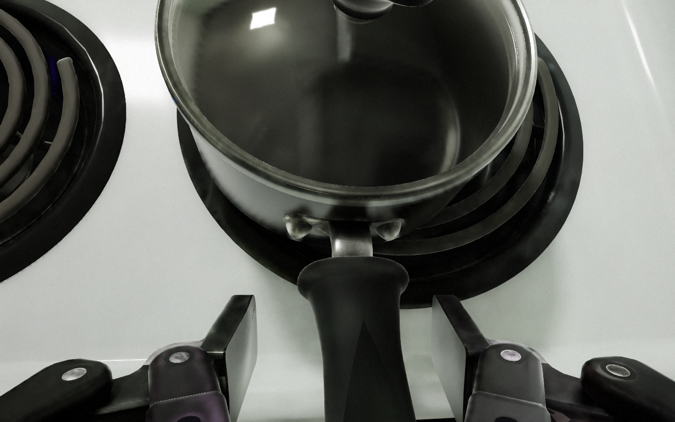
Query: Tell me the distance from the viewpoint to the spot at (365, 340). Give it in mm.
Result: 125 mm
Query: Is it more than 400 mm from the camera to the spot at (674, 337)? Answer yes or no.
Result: no
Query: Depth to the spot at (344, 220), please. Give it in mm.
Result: 169 mm
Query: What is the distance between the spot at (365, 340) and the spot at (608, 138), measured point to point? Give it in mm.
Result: 229 mm
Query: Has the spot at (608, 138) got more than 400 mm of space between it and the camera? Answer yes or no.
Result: no
